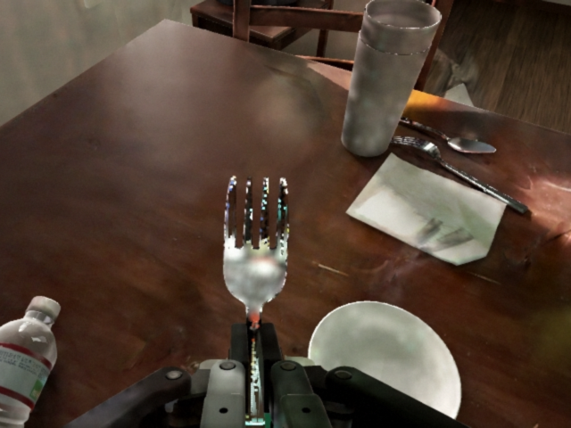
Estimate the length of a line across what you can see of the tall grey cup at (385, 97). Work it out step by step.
Physical size ≈ 7.9 cm
Edge pixels: (348, 90), (407, 102)
Size in the image = √((407 - 348)² + (102 - 90)²) = 60 px
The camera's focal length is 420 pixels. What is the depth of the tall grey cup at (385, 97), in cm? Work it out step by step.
Distance from the camera = focal length × physical size / size in the image = 420 × 7.9 / 60 = 55.3 cm
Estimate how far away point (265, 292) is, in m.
0.184
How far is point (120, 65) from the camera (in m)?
0.813
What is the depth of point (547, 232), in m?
0.541
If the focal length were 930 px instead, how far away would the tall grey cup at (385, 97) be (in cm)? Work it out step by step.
Distance from the camera = focal length × physical size / size in the image = 930 × 7.9 / 60 = 122.5 cm
